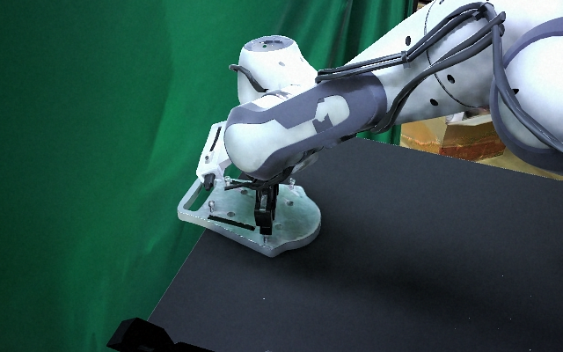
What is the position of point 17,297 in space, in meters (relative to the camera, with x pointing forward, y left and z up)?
(1.047, 0.546, -0.250)

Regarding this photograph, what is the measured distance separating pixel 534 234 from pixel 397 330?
15.26 inches

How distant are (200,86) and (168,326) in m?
0.464

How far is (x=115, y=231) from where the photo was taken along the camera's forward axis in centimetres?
107.6

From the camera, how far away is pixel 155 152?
1.026 m

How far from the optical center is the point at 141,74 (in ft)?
2.997

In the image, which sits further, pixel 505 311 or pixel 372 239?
pixel 372 239

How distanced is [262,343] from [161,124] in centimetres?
46.5

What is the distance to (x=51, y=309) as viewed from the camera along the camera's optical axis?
1116 millimetres

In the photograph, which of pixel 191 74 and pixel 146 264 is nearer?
pixel 191 74

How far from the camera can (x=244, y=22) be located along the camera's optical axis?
1.002 meters

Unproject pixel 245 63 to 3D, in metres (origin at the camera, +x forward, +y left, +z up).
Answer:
(0.687, 0.048, 0.152)

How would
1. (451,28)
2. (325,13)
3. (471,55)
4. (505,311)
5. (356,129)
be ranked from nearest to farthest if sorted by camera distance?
(471,55) < (451,28) < (356,129) < (505,311) < (325,13)

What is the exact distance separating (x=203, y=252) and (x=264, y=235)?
121 mm

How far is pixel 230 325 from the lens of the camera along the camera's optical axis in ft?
2.710

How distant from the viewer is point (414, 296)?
88.3cm

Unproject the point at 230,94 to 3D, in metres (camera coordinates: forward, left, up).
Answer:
(1.072, 0.107, 0.172)

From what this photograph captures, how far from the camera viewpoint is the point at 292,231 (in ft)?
3.160

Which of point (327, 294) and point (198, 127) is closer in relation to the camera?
point (327, 294)

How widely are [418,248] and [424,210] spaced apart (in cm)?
11.2

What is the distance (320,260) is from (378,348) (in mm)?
198

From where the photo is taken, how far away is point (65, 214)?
98.2cm

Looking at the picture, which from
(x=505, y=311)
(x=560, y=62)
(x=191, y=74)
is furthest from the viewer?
(x=191, y=74)
